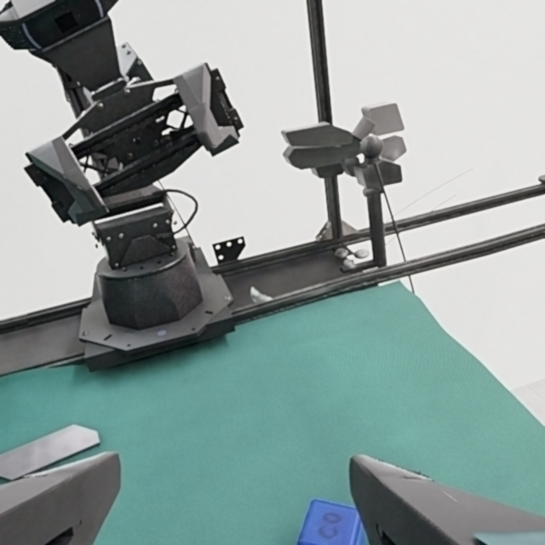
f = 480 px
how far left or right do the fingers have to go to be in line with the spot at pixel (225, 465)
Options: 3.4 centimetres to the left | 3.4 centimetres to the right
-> 3.4 centimetres to the left
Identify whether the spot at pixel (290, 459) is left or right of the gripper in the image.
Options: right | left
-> right
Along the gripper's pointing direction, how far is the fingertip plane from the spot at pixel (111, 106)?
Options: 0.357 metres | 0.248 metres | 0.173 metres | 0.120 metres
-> 0.248 metres
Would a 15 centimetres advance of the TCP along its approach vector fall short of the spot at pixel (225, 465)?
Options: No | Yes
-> Yes
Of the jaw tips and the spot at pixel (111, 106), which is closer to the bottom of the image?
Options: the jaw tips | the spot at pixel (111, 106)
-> the jaw tips
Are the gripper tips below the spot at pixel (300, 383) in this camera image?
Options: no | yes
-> yes
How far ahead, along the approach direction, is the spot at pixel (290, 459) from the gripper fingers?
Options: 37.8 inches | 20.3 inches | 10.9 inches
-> 10.9 inches
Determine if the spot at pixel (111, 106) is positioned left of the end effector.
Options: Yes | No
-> Yes
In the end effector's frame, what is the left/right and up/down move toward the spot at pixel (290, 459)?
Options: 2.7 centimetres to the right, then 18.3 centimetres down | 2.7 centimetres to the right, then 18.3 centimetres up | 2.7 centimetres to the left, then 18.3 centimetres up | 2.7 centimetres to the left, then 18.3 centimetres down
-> 2.7 centimetres to the right, then 18.3 centimetres down
